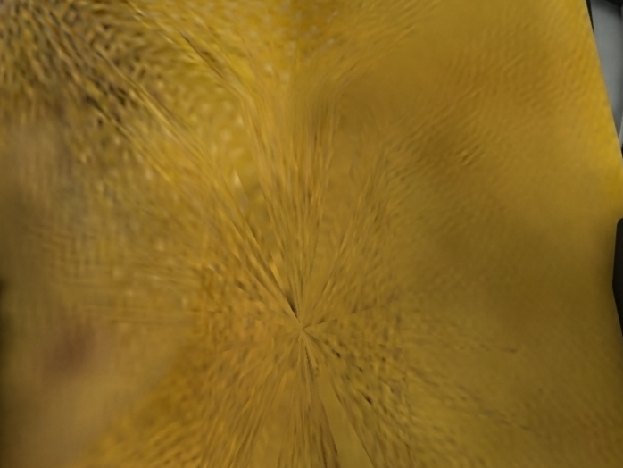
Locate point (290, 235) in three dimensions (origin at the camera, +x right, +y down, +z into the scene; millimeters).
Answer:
(-2, 0, 84)

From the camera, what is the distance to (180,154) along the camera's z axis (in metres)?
0.09

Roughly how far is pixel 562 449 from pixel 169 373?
0.04 m

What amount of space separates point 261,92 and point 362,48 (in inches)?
0.51

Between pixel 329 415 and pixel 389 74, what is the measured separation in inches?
1.55

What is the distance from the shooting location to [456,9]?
9.7cm

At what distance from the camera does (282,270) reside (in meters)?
0.08

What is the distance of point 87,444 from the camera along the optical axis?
0.245 ft

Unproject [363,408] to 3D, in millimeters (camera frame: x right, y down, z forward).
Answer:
(5, 16, 76)

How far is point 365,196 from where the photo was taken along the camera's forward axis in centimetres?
8.6

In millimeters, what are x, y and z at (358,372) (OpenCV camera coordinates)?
(4, 13, 78)

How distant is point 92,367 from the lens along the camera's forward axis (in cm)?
7.8

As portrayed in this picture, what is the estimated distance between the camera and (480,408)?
7.7 cm

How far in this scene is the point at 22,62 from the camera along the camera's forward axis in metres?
0.09

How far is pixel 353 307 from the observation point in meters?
0.08

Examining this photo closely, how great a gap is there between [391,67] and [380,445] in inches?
1.67

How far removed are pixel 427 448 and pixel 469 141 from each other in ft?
0.11

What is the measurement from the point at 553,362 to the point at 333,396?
0.85 inches
